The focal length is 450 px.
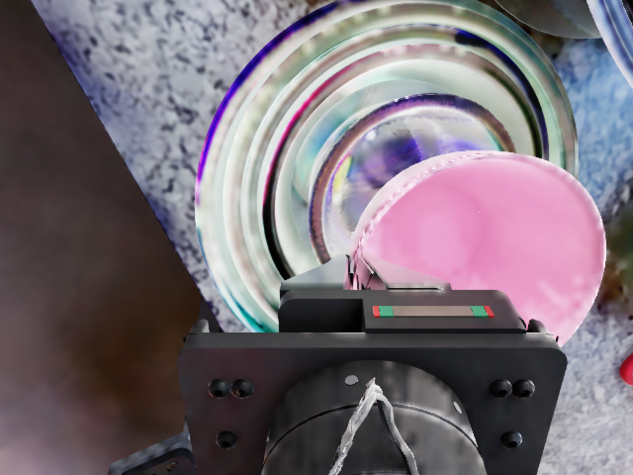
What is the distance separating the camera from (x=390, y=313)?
125 millimetres

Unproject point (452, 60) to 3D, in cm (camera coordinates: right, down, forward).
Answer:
(7.8, -10.1, 25.8)

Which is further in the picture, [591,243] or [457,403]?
[591,243]

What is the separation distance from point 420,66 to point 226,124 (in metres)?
0.12

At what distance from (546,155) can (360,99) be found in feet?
0.44

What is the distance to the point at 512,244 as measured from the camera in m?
0.25

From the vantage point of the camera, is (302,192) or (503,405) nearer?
(503,405)

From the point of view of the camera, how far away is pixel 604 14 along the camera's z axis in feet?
0.47

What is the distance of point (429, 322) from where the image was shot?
0.12 metres

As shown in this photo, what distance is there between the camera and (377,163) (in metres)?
0.32

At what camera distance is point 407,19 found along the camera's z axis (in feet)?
0.82

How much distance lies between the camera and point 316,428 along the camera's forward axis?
102 mm

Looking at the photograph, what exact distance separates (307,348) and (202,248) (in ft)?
0.60

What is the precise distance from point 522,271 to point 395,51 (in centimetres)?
14.1

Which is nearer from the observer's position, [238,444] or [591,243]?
[238,444]

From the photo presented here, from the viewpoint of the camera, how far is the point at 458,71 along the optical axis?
27.7 cm

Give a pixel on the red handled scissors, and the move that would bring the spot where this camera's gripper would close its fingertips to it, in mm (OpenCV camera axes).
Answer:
(626, 370), offset (329, 134, 276)

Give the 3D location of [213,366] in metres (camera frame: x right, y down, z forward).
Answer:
(-0.027, 0.034, 0.119)
